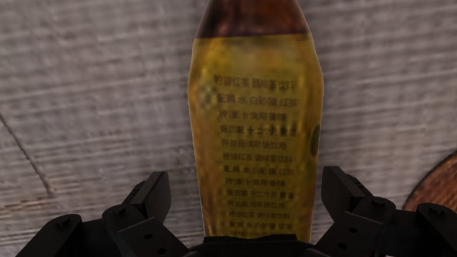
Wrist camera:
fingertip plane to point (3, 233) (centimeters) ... 3
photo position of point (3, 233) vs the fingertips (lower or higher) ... lower
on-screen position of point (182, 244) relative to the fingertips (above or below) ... below
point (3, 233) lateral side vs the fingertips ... left
